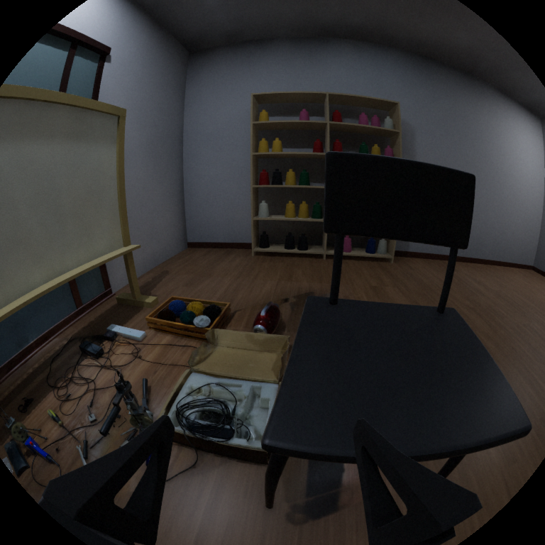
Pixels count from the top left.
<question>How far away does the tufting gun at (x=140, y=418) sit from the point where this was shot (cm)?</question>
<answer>51.4 cm.</answer>
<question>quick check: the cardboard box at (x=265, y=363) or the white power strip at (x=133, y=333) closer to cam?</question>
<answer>I'd say the cardboard box.</answer>
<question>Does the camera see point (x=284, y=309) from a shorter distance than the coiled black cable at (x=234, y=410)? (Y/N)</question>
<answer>N.</answer>
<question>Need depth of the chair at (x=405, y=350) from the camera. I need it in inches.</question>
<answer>Looks like 14.2 in.</answer>
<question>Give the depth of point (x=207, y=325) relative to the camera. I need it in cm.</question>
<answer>The depth is 110.8 cm.</answer>
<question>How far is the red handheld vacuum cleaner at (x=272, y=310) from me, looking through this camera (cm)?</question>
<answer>I'd estimate 118.4 cm.</answer>
